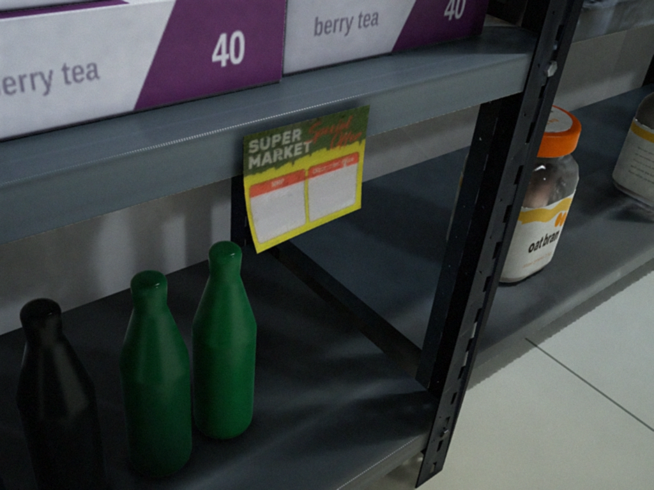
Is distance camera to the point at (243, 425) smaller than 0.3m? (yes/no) no
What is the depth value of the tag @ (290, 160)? 0.383m
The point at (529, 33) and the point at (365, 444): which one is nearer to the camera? the point at (529, 33)
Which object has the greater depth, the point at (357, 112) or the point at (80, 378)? the point at (80, 378)
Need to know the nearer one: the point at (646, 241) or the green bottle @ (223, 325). the green bottle @ (223, 325)
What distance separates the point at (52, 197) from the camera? 0.307m
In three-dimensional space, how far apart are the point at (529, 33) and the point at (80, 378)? 0.440m
